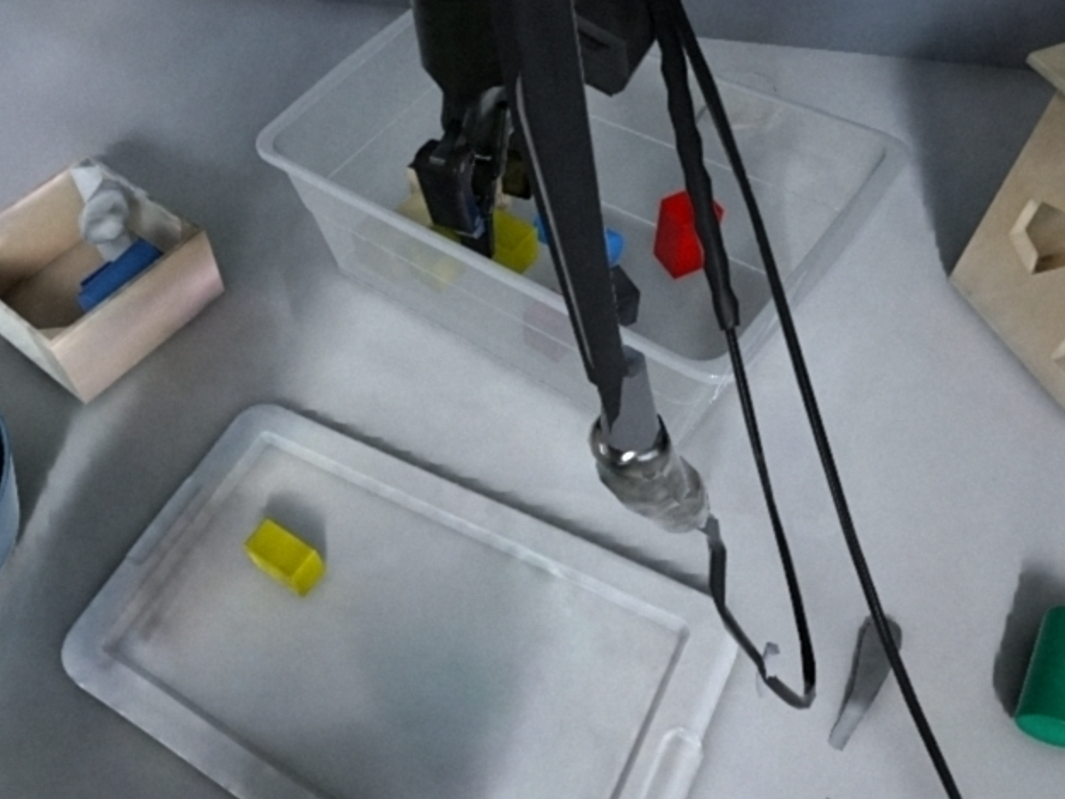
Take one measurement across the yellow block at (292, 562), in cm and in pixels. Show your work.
Actual size: about 4.5 cm
Edge pixels: (252, 534), (318, 580)
Apparent size = sqrt((318 - 252)^2 + (580 - 534)^2) = 80 px
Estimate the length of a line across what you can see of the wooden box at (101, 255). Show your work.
Actual size: about 14.4 cm
Edge pixels: (3, 334), (165, 204)
Apparent size = sqrt((165 - 3)^2 + (334 - 204)^2) = 208 px
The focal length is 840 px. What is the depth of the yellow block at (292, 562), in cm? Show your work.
Distance = focal length * actual size / apparent size = 840 * 4.5 / 80 = 47.2 cm
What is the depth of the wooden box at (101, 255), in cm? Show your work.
Distance = focal length * actual size / apparent size = 840 * 14.4 / 208 = 58.2 cm
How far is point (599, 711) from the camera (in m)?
0.426
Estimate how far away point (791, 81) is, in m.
0.659
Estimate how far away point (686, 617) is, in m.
0.437
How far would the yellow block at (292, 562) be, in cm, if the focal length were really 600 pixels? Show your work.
Distance = focal length * actual size / apparent size = 600 * 4.5 / 80 = 33.8 cm
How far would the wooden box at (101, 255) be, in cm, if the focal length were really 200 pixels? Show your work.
Distance = focal length * actual size / apparent size = 200 * 14.4 / 208 = 13.8 cm
